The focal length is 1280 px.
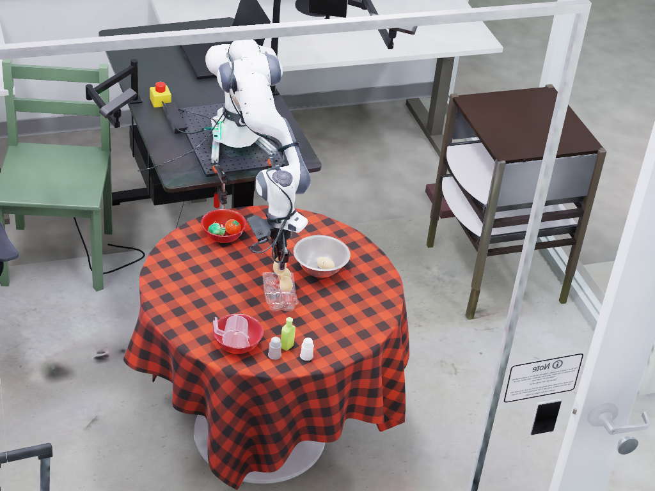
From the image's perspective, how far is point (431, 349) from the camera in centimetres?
532.8

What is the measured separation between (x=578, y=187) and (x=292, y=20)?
5.231 ft

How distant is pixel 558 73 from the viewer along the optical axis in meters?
5.639

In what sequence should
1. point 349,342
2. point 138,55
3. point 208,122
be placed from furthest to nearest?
point 138,55
point 208,122
point 349,342

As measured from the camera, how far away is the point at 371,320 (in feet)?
14.153

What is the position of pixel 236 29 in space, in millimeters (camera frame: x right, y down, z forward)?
(-169, -404, 2396)

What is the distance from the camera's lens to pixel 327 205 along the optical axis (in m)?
6.058

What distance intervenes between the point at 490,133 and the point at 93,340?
71.44 inches

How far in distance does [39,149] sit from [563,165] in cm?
218.7

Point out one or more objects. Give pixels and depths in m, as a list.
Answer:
- clear plastic egg carton (278, 296): 4.331 m
- metal bowl (304, 249): 4.515 m
- green bottle (290, 334): 4.124 m

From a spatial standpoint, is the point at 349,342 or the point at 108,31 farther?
the point at 108,31

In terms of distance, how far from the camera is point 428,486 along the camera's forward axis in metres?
4.738

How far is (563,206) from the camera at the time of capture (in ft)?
18.076

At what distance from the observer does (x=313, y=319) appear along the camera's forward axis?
429.4 cm

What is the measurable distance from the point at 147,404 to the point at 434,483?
1139 mm

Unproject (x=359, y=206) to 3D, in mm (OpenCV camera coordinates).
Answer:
(153, -186, 6075)

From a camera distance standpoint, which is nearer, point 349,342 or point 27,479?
point 349,342

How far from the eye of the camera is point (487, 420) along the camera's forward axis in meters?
3.338
